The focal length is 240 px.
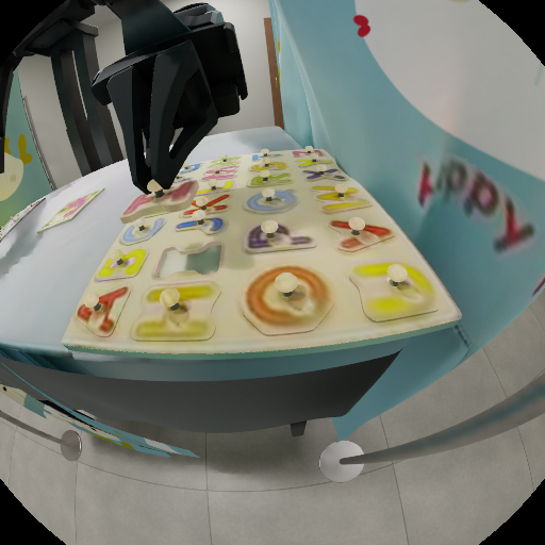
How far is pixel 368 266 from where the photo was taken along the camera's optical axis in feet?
0.378

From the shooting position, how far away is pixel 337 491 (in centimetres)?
47.8

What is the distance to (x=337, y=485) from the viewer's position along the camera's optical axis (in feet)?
1.612

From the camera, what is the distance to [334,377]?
0.121 meters

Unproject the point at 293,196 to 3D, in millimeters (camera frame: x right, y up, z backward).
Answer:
(17, 61, -181)

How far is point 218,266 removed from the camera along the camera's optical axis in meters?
0.132

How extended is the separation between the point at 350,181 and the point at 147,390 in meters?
0.234

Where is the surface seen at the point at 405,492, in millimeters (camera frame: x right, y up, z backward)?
(418, -693, -422)

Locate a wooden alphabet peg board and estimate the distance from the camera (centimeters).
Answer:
(177, 252), 14.6 centimeters

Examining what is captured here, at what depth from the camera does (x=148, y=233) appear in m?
0.163

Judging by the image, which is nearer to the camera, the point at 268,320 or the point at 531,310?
the point at 268,320

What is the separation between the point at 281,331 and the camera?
9.3 cm

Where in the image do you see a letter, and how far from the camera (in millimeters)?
(95,316), 105 millimeters

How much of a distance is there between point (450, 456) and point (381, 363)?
871 millimetres

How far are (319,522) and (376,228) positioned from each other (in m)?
0.820

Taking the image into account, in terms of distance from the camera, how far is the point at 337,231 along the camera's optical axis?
141 mm

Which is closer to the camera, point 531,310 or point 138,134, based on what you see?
point 138,134

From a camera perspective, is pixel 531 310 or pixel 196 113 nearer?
pixel 196 113

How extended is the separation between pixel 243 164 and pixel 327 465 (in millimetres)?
804
